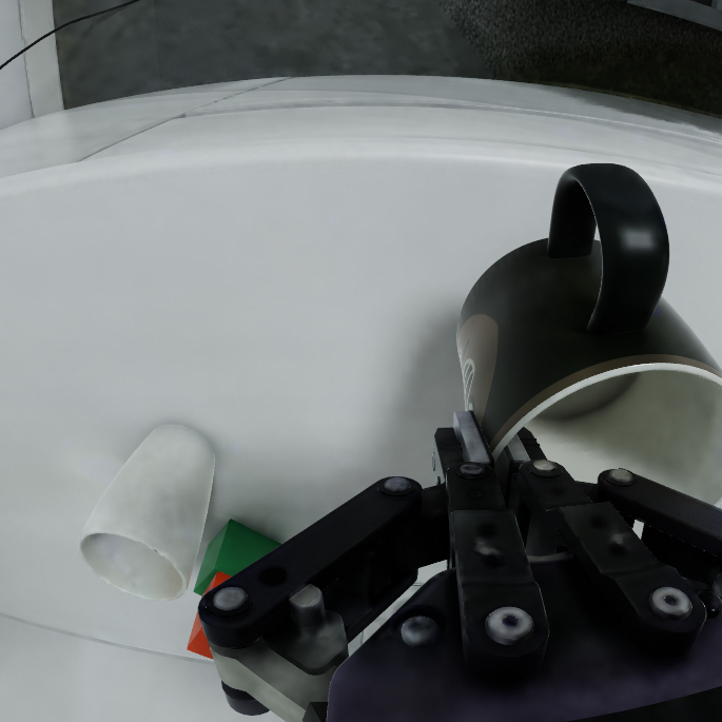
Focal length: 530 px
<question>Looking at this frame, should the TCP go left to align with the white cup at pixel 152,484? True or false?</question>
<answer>true</answer>
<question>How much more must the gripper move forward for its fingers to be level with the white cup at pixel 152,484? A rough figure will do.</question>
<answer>4 inches</answer>
